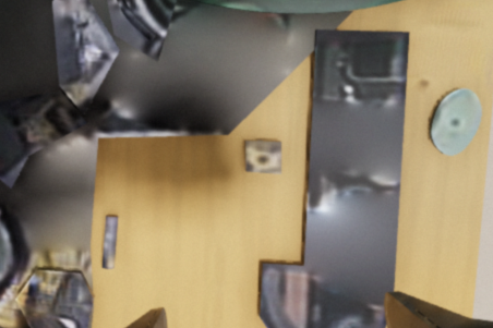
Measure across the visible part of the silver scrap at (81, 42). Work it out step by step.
Real size ~ 1.7 cm
Endpoints: (56, 58), (106, 28)
Size in pixels = sqrt((106 - 56)**2 + (58 - 28)**2) = 58 px
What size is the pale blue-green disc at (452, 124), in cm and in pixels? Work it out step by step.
Real size ~ 2.2 cm
Endpoints: (440, 151), (470, 90)
Size in pixels = sqrt((470 - 440)**2 + (151 - 90)**2) = 68 px
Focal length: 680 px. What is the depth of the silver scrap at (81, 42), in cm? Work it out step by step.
Distance from the camera = focal length * real size / size in pixels = 680 * 1.7 / 58 = 19.9 cm
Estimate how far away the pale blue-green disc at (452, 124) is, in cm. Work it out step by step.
Distance from the camera = focal length * real size / size in pixels = 680 * 2.2 / 68 = 22.0 cm
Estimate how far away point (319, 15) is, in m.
0.211
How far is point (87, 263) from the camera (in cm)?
21.9
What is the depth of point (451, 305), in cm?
23.7
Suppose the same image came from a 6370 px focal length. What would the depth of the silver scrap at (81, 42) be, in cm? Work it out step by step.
Distance from the camera = focal length * real size / size in pixels = 6370 * 1.7 / 58 = 186.7 cm
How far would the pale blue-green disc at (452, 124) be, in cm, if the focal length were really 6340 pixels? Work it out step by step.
Distance from the camera = focal length * real size / size in pixels = 6340 * 2.2 / 68 = 205.1 cm
